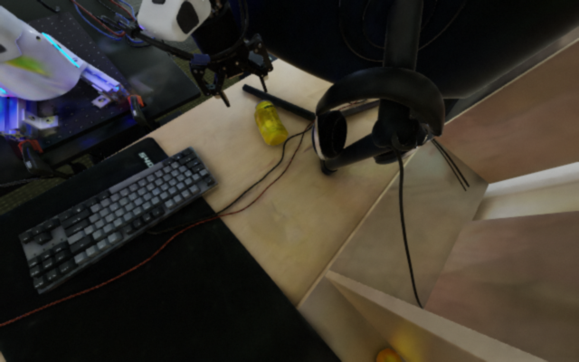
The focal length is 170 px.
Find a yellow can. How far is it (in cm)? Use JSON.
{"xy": [272, 121], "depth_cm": 47.5}
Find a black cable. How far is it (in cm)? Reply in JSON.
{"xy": [412, 277], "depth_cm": 33.4}
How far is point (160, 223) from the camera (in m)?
0.404
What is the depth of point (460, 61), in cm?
34.2
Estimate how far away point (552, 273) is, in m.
0.300
